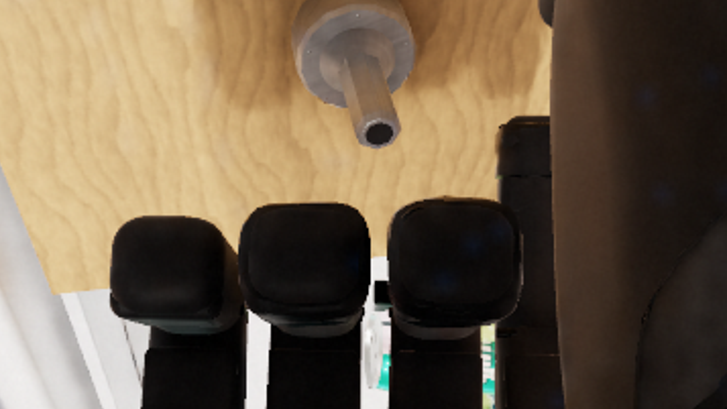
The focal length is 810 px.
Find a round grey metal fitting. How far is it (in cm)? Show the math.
Pixel: (341, 60)
Edge pixels: (319, 100), (407, 16)
Size in the image = sqrt((407 - 319)**2 + (100 - 16)**2) = 122 px
Real size ~ 2.9 cm
Depth = focal length * real size / size in the image = 810 * 2.9 / 122 = 19.3 cm
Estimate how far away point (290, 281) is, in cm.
9.9
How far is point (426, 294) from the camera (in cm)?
9.6
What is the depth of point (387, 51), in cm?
19.3
